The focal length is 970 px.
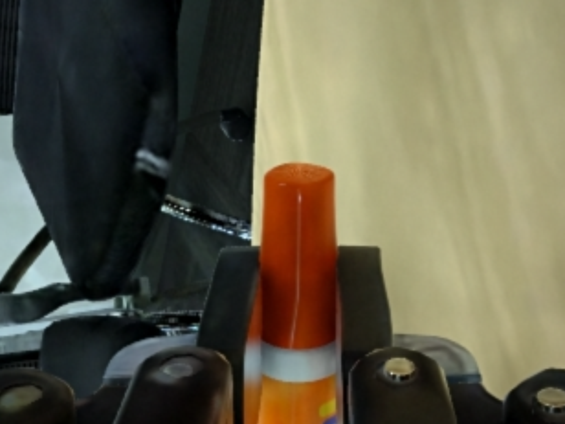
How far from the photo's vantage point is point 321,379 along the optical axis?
0.523 ft

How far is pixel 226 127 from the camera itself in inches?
69.89

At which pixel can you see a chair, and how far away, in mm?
[77, 72], 1134 mm

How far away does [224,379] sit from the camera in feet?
0.40

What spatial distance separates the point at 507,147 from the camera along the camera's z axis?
0.19 metres

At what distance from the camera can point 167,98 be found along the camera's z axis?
3.370 feet

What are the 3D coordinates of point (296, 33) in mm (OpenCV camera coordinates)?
(4, -47, 253)

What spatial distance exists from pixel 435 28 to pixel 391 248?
0.05 meters

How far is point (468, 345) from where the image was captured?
0.668 feet

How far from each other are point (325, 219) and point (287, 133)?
0.11 m

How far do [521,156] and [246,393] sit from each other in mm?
78

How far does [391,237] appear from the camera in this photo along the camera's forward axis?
0.735ft

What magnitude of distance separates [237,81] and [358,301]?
1.70 metres

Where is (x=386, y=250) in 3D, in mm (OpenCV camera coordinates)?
(24, 9, 226)

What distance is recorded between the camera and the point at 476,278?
0.655ft
